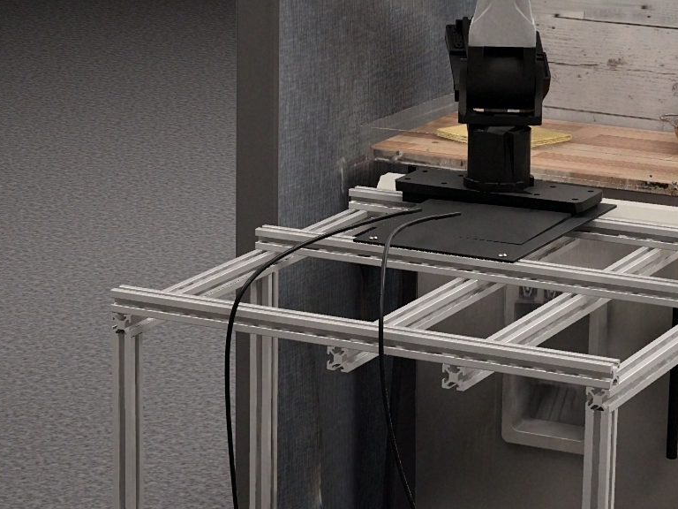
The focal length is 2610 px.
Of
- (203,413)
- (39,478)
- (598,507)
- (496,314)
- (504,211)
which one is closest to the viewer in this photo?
(598,507)

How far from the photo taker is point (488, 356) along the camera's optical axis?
6.872ft

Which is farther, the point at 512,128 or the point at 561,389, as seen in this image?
the point at 561,389

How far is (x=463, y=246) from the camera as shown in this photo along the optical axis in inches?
94.18

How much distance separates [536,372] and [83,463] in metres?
1.677

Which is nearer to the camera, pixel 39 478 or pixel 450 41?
pixel 450 41

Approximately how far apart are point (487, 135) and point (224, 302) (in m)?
0.437

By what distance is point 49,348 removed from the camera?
420.5 centimetres

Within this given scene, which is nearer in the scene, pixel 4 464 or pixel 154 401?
pixel 4 464

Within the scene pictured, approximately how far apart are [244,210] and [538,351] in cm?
73.2

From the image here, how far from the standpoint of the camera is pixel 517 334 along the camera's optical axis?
219.5 centimetres

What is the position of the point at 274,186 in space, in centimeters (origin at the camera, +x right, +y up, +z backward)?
(-6.8, 7.1, -273.8)

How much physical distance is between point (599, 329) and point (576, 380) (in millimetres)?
722

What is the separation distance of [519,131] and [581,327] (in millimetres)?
354

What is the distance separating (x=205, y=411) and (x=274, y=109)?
49.01 inches

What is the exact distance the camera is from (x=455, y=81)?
282.0 cm

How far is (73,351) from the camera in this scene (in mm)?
4192

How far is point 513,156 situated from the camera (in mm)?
2540

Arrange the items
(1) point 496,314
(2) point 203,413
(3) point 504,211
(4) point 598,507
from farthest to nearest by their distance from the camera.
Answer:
(2) point 203,413, (1) point 496,314, (3) point 504,211, (4) point 598,507

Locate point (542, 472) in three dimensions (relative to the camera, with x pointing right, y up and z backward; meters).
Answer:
(0.223, -0.238, -2.851)

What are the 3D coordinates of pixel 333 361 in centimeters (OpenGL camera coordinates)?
(-0.5, -8.9, -216.4)

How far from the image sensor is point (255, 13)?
269.7 centimetres

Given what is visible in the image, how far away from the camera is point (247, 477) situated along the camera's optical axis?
2.825 m
